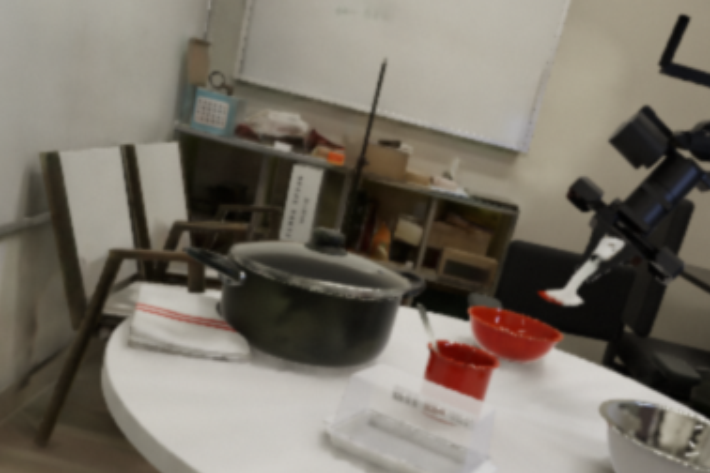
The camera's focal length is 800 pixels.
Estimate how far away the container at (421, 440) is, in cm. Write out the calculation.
Actual size ~ 15.7 cm
Edges: (343, 394), (488, 449)
Apparent size = sqrt((488 - 343)**2 + (449 - 394)**2) = 155 px
Depth = focal length * actual size / apparent size = 800 * 15.7 / 155 = 81.0 cm
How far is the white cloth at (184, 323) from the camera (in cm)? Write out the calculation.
Actual size ~ 13.1 cm
Edges: (133, 315), (238, 332)
Apparent size = sqrt((238 - 133)**2 + (332 - 315)**2) = 106 px
Depth = focal length * actual size / apparent size = 800 * 13.1 / 106 = 98.9 cm
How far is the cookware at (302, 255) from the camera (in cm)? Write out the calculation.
Actual size ~ 23.1 cm
Edges: (236, 242), (399, 274)
Apparent size = sqrt((399 - 236)**2 + (274 - 242)**2) = 166 px
Depth = focal length * actual size / apparent size = 800 * 23.1 / 166 = 111.3 cm
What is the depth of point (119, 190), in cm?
240.2
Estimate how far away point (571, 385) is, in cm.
126.3
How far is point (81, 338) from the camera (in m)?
2.069
